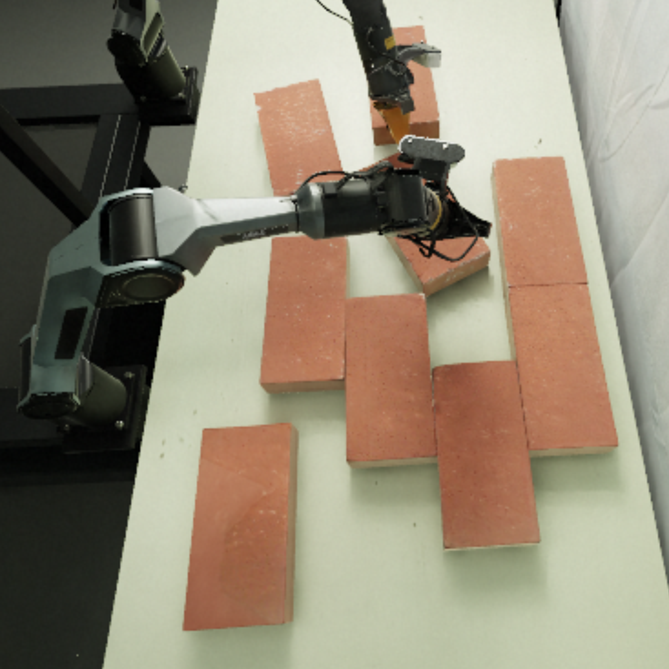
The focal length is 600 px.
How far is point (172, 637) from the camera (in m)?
0.735
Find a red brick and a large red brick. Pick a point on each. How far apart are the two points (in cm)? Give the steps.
Red brick: at (544, 190), depth ~ 95.9 cm
Large red brick: at (307, 281), depth ~ 89.5 cm
Difference in the image plane ~ 39.7 cm
Depth difference = 95.9 - 89.5 = 6.4 cm
Total distance = sqrt(difference in the image plane**2 + depth difference**2) = sqrt(39.7**2 + 6.4**2) = 40.2 cm
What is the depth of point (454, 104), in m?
1.110
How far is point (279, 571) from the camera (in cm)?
72.0
